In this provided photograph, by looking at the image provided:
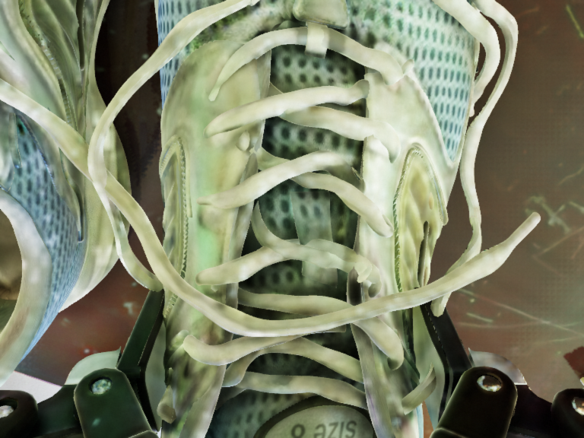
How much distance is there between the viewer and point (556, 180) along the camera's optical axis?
24.4cm

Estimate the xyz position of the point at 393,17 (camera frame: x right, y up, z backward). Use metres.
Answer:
(0.026, 0.051, -0.138)

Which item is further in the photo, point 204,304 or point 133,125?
point 133,125

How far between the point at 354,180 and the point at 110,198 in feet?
0.19

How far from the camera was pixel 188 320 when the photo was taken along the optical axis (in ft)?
0.43

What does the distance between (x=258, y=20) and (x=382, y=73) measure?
0.03 meters

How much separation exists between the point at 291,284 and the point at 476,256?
45 millimetres

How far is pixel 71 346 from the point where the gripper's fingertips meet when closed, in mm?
163

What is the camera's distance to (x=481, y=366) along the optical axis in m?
0.12

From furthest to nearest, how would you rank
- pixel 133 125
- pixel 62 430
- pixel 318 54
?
pixel 133 125
pixel 318 54
pixel 62 430

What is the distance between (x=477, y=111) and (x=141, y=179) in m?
0.15

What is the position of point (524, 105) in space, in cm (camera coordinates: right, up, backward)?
(9.7, 4.8, -22.9)

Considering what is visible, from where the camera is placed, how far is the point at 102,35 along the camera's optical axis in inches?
8.47

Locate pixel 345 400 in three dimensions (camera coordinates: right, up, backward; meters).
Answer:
(0.013, -0.043, -0.130)

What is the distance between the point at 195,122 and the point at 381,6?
0.05 meters

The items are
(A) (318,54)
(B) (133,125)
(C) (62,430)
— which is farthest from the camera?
(B) (133,125)

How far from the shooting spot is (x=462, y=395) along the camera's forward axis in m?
0.11

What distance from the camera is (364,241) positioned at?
0.13 m

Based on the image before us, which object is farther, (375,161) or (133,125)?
(133,125)

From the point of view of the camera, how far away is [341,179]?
0.438 ft

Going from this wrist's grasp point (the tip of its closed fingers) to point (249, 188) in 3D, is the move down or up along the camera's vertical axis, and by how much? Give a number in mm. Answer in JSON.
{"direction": "up", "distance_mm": 36}

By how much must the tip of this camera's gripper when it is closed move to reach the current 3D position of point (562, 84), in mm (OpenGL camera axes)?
(110, 84, -53)

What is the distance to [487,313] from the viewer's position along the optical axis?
0.902ft

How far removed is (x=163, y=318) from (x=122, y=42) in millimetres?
125

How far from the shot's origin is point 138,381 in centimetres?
12.6

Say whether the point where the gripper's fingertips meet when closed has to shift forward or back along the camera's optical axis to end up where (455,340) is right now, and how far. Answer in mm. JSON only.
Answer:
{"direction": "back", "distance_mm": 37}
